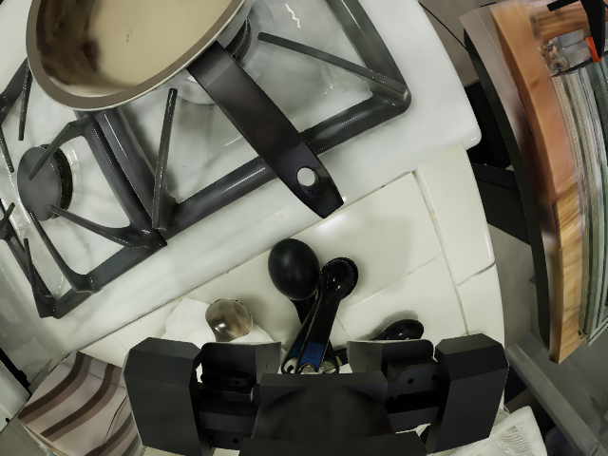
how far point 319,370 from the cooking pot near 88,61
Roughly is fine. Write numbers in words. thirty-two centimetres
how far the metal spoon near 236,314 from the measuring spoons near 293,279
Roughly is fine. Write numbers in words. six centimetres
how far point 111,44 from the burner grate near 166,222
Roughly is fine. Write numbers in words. fifteen centimetres
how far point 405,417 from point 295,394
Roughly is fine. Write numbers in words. six centimetres
